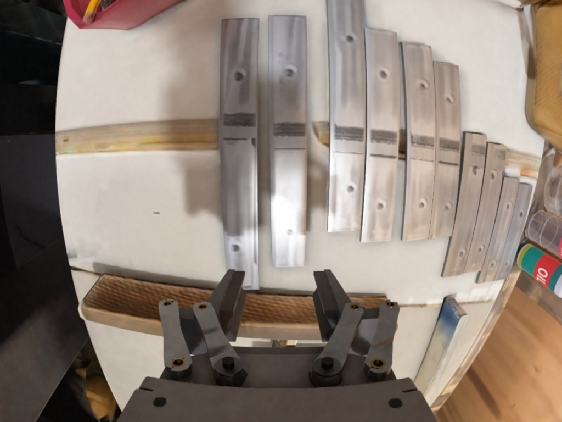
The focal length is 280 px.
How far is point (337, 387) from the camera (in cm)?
7.4
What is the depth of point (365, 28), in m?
0.208
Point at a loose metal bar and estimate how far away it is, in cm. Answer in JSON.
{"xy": [241, 39], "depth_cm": 20.8}
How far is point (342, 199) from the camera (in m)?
0.257
